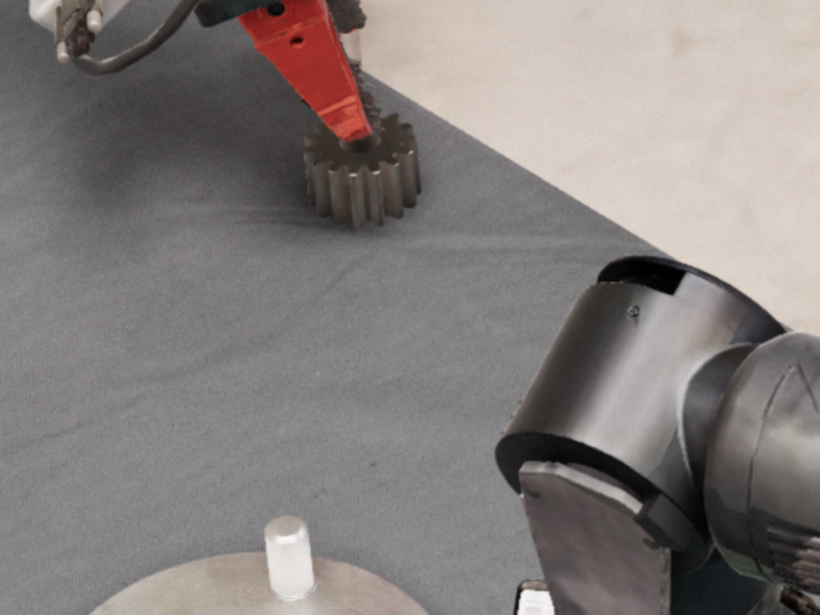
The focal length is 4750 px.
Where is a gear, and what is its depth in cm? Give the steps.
Pixel: (380, 175)
Endpoints: (306, 174), (419, 163)
Span in the image = √((419 − 306)² + (174 − 163)²) = 114 px
True span ≈ 4.3 cm
Depth = focal length × true span ÷ span in the image = 4750 × 4.3 ÷ 114 = 179.2 cm
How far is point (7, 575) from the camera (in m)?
1.633
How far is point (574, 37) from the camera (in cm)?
339.2
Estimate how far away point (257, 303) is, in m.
1.743
